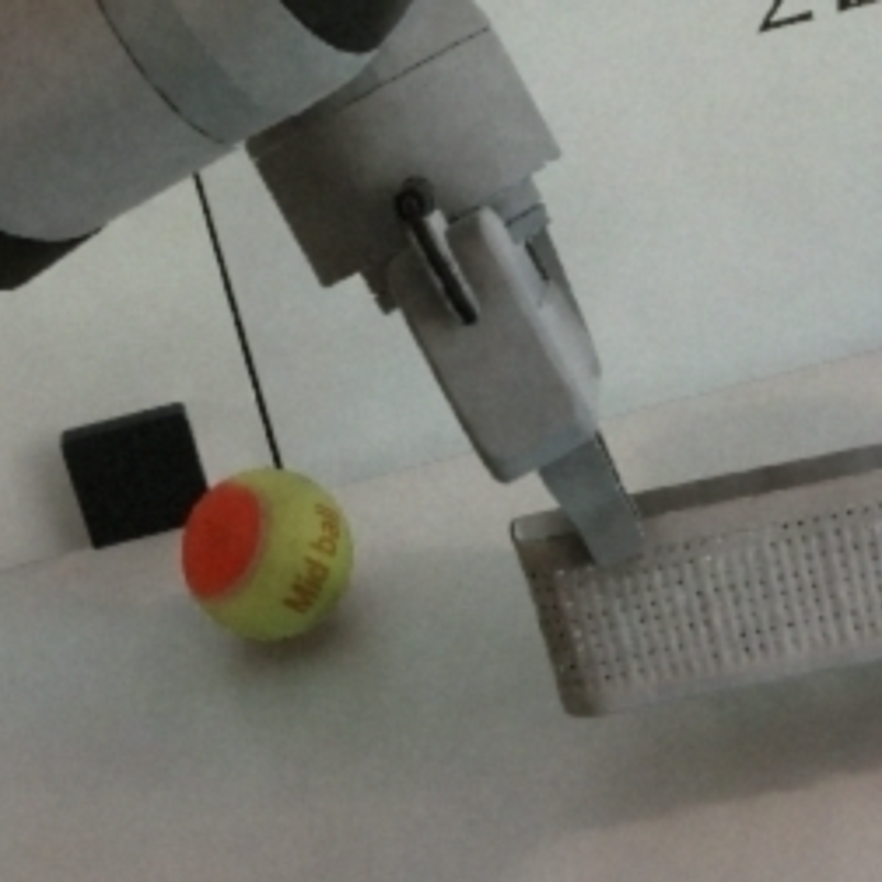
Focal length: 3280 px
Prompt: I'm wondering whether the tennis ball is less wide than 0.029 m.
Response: no

